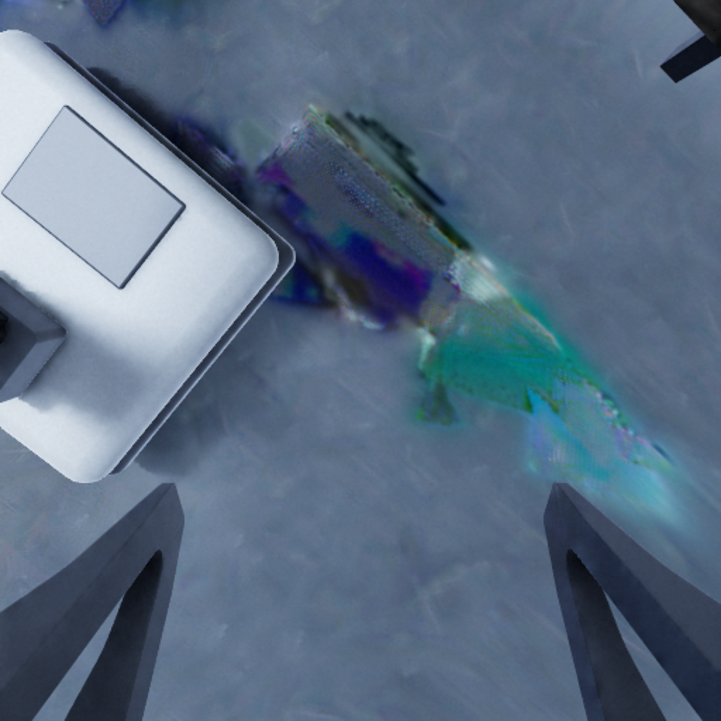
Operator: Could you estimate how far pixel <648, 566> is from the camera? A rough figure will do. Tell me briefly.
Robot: Looks like 0.09 metres.
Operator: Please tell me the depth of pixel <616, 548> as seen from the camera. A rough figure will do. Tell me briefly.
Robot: About 0.10 metres from the camera.
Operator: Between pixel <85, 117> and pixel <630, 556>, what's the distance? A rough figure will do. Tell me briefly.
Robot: Looks like 0.82 metres.
